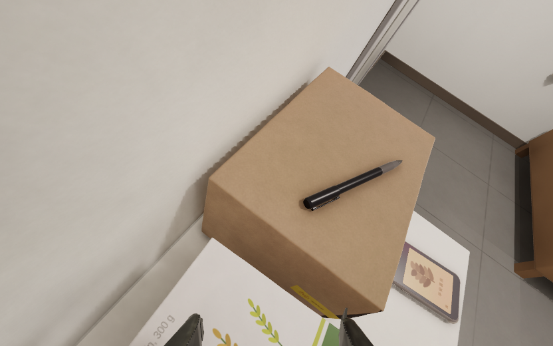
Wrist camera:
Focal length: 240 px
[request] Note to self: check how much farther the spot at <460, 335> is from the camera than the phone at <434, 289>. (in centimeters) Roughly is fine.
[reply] about 75 centimeters
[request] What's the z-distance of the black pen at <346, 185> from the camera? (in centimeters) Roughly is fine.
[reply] about 23 centimeters
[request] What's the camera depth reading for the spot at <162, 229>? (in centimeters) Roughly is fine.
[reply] about 23 centimeters
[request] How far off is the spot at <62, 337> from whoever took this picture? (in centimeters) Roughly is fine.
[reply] about 19 centimeters
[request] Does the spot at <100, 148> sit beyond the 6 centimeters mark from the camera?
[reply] yep
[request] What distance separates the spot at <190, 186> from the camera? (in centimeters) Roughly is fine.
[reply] about 22 centimeters
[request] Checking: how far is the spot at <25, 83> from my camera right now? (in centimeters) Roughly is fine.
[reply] about 6 centimeters
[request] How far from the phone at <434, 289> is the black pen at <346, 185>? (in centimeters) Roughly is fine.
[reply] about 28 centimeters
